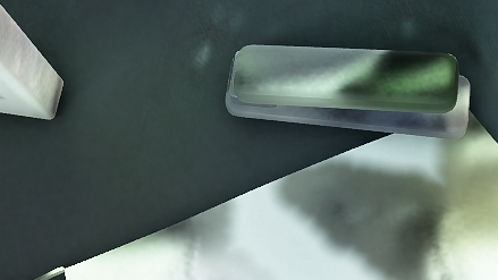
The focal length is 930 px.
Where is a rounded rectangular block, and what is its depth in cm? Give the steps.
Location: (360, 98)
Opposite edges: (229, 73), (469, 98)
Size in pixels = sqrt((469 - 229)^2 + (98 - 73)^2) = 241 px
Real size: about 11.5 cm
Depth = focal length * real size / size in pixels = 930 * 11.5 / 241 = 44.4 cm
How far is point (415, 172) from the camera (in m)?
0.442
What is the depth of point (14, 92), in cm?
42.3
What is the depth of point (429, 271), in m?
0.427
